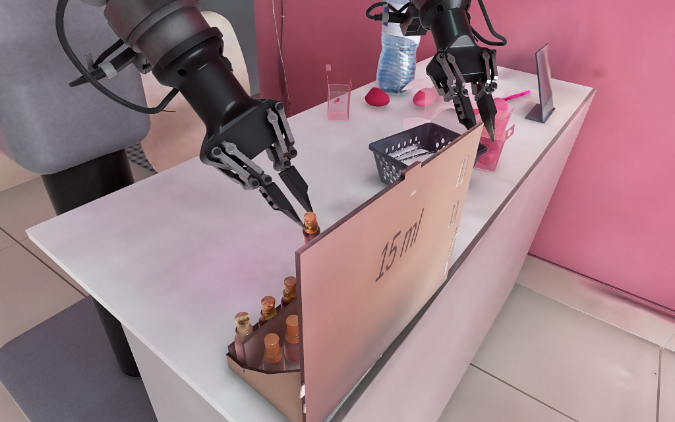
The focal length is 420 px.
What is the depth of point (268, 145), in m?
0.399
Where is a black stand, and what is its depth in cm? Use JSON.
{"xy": [538, 113], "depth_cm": 94.0}
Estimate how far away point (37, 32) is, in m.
0.486
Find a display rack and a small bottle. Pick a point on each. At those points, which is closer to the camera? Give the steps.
Display rack: pixel (349, 287), depth ≈ 28.9 cm
Small bottle: pixel (272, 360), depth ≈ 35.3 cm
Comparison: 28.9 < 35.3
Answer: display rack
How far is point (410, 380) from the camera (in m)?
0.550
